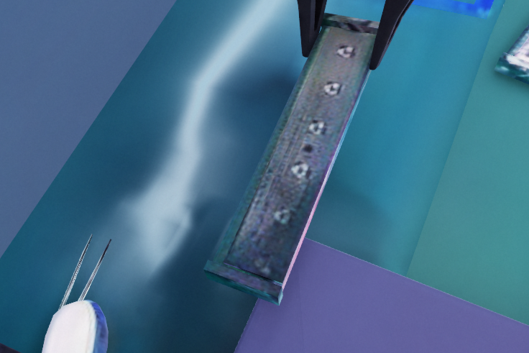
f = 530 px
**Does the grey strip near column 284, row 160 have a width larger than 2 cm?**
Yes

